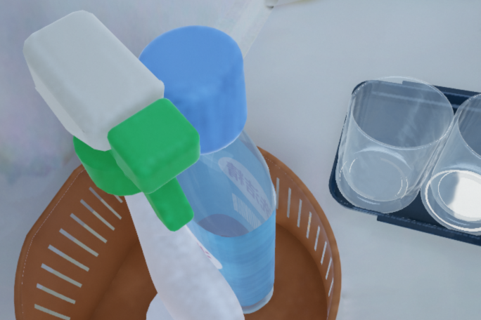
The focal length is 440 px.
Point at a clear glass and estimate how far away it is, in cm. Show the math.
Position in the image: (370, 158)
Opposite edges: (377, 211), (409, 76)
Span in the image = √((409 - 377)² + (211 - 76)²) = 139 px
Physical span ≈ 10.4 cm
Depth = focal length · physical span / span in the image = 440 · 10.4 / 139 = 32.9 cm
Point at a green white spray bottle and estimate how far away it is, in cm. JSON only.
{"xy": [144, 164], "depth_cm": 10.2}
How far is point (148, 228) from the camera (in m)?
0.191
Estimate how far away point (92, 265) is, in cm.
33.5
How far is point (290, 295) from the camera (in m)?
0.329
